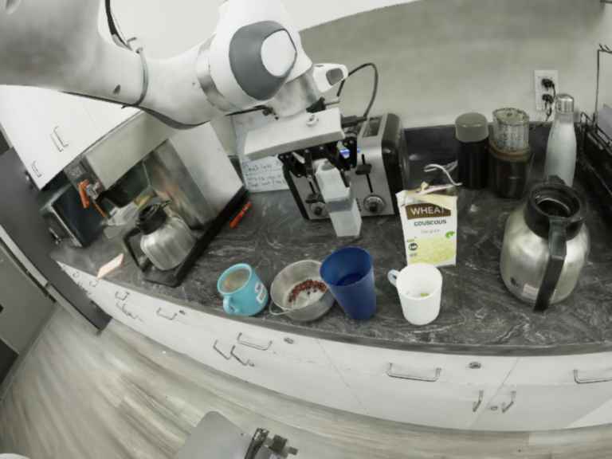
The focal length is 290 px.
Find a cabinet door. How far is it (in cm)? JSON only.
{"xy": [304, 379], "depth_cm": 84.4}
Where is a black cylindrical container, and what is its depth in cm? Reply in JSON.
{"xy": [471, 177], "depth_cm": 62.5}
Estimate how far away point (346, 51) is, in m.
0.698
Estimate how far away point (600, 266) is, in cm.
34.4
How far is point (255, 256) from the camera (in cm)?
74.2
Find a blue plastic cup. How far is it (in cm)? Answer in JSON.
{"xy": [351, 290], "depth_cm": 41.9}
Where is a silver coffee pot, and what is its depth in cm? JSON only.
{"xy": [557, 250], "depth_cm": 26.4}
